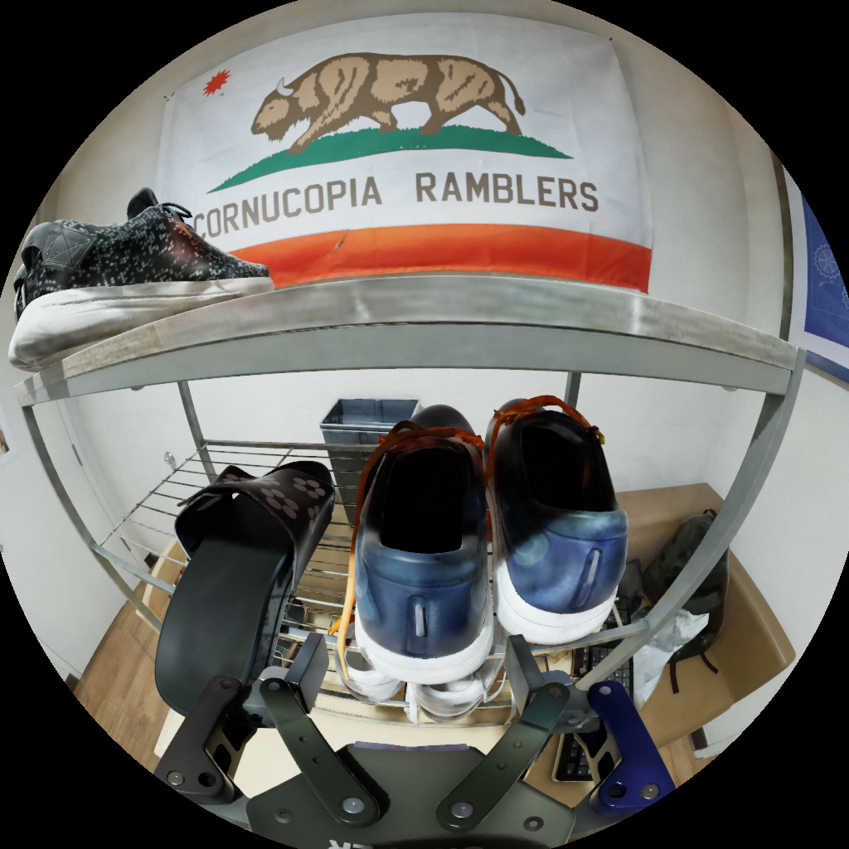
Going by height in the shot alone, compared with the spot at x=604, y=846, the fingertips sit higher.
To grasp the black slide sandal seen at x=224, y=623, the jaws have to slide left.
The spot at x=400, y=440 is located 12.0 cm from the end effector's fingertips.
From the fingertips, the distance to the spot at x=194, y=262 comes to 30.1 cm.
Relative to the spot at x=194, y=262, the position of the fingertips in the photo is lower.
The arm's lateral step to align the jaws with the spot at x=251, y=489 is 12.8 cm to the left.
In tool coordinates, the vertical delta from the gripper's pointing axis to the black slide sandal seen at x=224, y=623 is 2.8 cm down.
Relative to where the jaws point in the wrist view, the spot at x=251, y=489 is 6.0 cm up.
